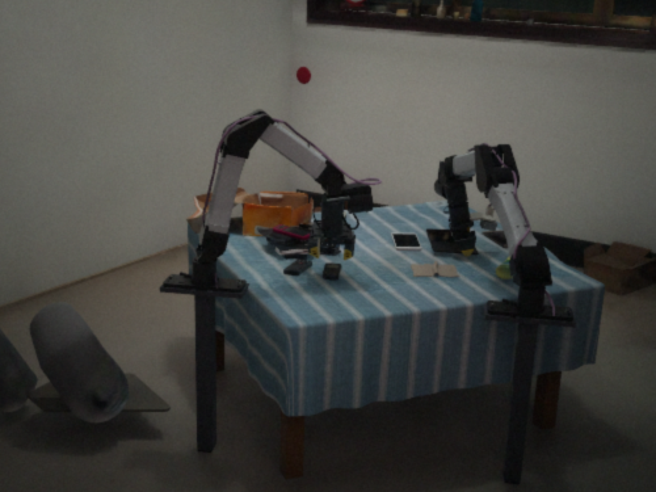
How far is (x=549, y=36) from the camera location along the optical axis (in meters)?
3.905

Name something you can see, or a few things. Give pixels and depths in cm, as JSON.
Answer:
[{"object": "small brown cardboard box", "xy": [642, 273], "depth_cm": 381.4}, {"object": "creased tan sheet", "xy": [416, 268], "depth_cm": 252.2}, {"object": "white smartphone", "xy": [415, 244], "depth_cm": 270.3}]

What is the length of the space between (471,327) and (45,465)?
1.137 meters

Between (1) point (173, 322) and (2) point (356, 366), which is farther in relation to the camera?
(1) point (173, 322)

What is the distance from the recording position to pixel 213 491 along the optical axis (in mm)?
2273

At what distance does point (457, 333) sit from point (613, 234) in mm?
1915

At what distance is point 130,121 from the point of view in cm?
378.9

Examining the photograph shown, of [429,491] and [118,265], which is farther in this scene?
[118,265]

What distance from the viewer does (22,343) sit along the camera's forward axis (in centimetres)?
311.1

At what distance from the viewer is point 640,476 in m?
2.397

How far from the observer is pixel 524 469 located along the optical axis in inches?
95.20

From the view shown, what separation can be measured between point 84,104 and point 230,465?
68.91 inches

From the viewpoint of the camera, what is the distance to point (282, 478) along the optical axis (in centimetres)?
234.1

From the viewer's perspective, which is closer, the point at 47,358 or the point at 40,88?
the point at 47,358

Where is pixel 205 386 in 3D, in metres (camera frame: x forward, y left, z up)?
(2.392, 0.316, -0.361)

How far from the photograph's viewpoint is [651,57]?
372.3 cm

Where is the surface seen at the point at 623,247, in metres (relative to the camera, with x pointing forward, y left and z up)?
(3.920, -1.247, -0.006)

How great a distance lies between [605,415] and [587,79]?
168.2 cm
